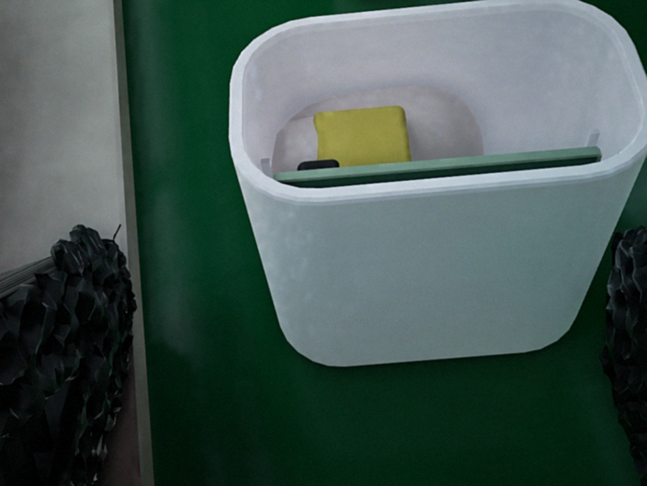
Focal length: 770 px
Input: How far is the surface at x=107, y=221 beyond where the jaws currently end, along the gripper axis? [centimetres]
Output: That'd be 1.7 cm.
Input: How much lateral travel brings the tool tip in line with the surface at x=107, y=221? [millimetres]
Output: Should be 40 mm left.
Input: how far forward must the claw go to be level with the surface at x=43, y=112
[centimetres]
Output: Close to 3.9 cm.
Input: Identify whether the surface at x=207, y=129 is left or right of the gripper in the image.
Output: Going by the photo, left.
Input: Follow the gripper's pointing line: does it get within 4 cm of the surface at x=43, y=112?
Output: nope
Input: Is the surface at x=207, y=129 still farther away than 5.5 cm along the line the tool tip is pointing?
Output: nope
